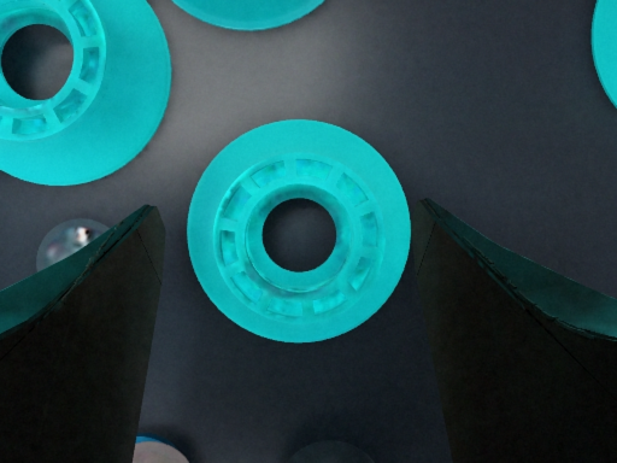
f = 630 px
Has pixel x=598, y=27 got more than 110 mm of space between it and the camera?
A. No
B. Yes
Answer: B
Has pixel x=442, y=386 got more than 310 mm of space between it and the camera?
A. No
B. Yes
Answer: A
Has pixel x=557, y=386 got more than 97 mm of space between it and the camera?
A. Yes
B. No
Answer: B
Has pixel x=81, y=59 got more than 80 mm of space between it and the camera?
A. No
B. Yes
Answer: B
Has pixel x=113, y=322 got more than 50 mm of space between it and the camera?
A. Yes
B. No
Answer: A
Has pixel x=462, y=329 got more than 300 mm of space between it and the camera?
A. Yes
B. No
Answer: B
